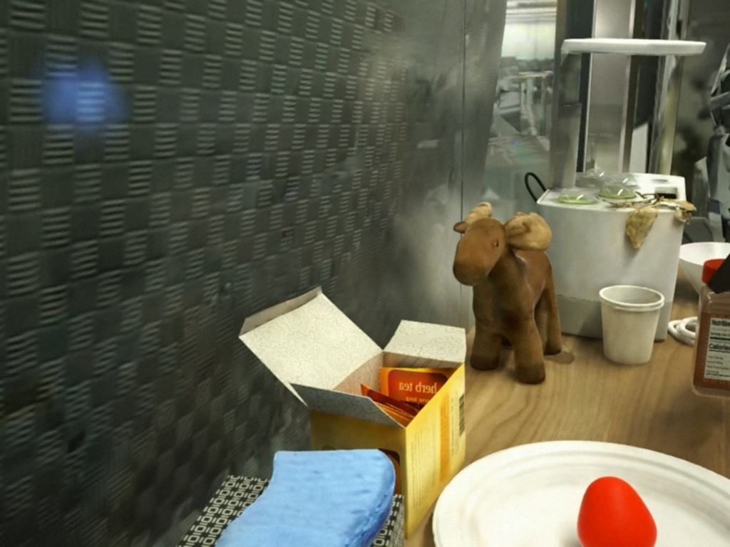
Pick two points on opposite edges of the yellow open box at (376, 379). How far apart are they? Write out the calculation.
Physical size ≈ 17.6 cm
Endpoints: (291, 299), (463, 461)
Apparent size = √((463 - 291)² + (461 - 299)²) = 236 px
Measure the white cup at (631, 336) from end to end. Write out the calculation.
Physical size ≈ 8.3 cm
Endpoints: (631, 285), (631, 364)
Apparent size = 364 - 285 = 79 px
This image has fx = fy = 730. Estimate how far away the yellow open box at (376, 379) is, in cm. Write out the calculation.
Depth = focal length × physical size / apparent size = 730 × 17.6 / 236 = 54.4 cm
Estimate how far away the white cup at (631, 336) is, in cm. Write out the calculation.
Depth = focal length × physical size / apparent size = 730 × 8.3 / 79 = 76.7 cm
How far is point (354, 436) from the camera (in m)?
0.47
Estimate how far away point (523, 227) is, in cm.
62.7
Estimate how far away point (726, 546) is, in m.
0.45
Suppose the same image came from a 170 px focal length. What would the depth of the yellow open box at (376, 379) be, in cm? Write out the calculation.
Depth = focal length × physical size / apparent size = 170 × 17.6 / 236 = 12.7 cm
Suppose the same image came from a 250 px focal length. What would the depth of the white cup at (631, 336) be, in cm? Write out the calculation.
Depth = focal length × physical size / apparent size = 250 × 8.3 / 79 = 26.3 cm
